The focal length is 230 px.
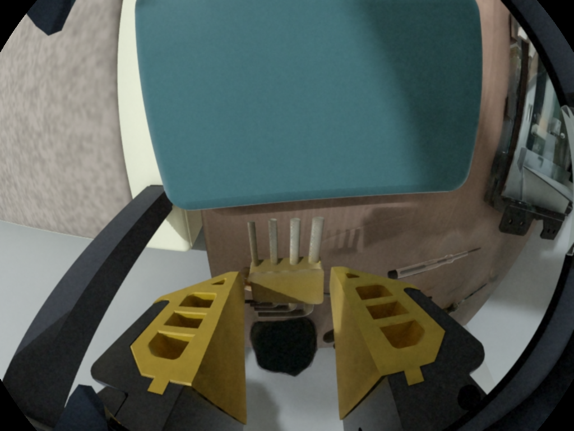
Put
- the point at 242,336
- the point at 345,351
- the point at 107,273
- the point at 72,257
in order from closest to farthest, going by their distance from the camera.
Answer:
the point at 345,351, the point at 242,336, the point at 107,273, the point at 72,257

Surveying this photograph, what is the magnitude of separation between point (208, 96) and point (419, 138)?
11.3 cm

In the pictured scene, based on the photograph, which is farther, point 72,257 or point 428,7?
point 72,257

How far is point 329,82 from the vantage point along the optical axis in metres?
0.09

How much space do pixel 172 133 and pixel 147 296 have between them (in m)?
0.38

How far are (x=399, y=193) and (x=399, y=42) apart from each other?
0.09 metres

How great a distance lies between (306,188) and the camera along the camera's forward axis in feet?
0.40

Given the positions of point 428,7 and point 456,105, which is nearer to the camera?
point 428,7

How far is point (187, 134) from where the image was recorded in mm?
104

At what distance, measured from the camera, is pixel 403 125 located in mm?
104

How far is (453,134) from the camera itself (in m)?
0.10

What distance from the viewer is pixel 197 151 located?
0.358 ft

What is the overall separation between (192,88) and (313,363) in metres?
0.36

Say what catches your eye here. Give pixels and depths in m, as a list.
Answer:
- clear screwdriver (401,273): 0.199 m

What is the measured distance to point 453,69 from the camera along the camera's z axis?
8.4 centimetres

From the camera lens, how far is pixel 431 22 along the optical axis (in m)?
0.07

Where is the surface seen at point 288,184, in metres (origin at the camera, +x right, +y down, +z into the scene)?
(0.001, -0.017, 0.121)

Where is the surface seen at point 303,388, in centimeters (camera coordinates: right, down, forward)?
(2.3, 24.2, 25.4)
